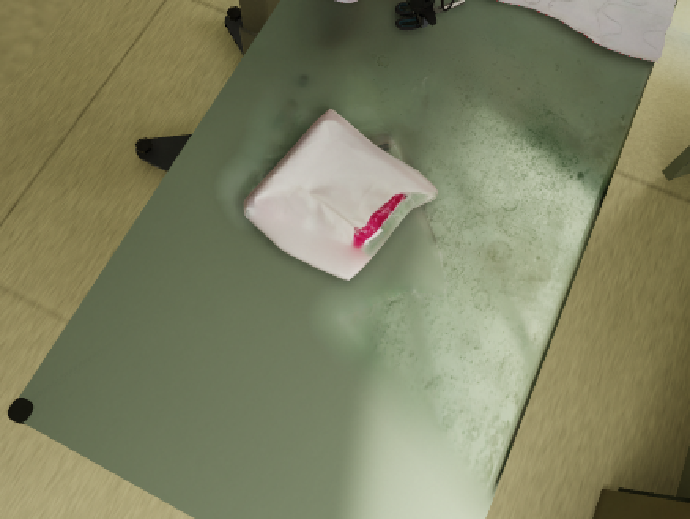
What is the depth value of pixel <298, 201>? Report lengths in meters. 1.49
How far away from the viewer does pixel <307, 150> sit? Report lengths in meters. 1.54
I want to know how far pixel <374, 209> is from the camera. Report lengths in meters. 1.49
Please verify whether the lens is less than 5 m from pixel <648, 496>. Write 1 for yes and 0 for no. 1
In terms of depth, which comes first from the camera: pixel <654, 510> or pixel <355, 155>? pixel <355, 155>
